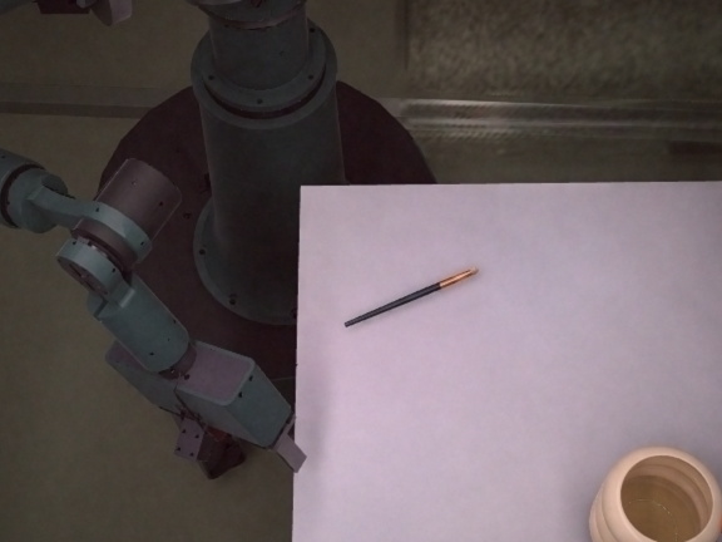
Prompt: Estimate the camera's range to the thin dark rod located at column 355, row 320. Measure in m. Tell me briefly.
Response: Maybe 1.31 metres.

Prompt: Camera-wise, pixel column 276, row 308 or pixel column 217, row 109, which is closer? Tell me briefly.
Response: Should be pixel column 217, row 109.

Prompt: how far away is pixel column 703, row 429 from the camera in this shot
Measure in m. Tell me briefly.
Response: The camera is 1.26 metres from pixel column 703, row 429.

